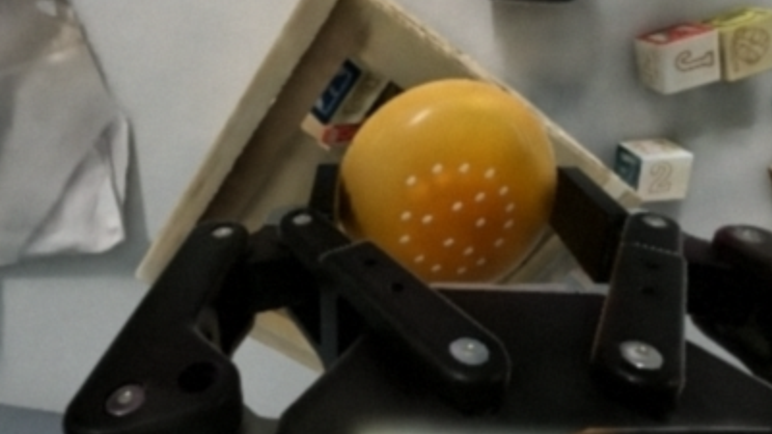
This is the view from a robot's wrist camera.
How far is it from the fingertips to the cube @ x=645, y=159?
roughly 184mm

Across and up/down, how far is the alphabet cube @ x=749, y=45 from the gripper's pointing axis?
right by 184mm, up by 35mm

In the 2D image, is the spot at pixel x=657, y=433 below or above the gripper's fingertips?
below

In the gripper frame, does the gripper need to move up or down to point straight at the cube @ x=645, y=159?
down

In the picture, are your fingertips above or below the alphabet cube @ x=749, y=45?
below

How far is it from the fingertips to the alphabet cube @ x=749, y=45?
roughly 217mm

